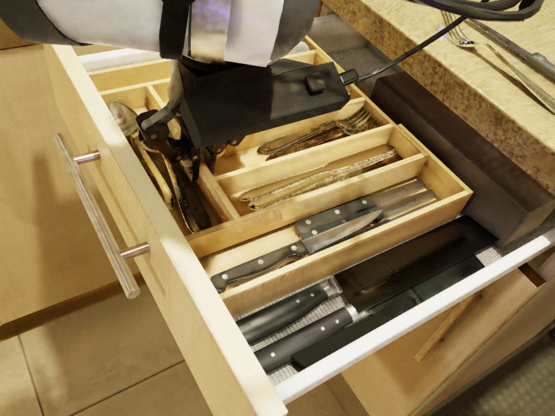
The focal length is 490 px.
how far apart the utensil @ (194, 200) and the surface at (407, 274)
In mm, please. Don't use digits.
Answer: Two hundred thirty-eight millimetres
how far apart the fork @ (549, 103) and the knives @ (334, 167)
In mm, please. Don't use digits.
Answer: Two hundred thirty-six millimetres
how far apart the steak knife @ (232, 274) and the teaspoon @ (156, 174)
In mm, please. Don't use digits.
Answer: One hundred forty-six millimetres
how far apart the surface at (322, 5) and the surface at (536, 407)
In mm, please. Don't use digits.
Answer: One thousand ninety-three millimetres
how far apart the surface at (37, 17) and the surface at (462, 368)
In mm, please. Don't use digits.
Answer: Seven hundred ninety millimetres
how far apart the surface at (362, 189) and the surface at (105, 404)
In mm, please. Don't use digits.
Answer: Eight hundred twenty-nine millimetres
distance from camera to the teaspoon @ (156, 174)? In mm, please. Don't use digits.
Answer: Five hundred thirty-three millimetres
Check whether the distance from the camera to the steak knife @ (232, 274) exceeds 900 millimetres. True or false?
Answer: False
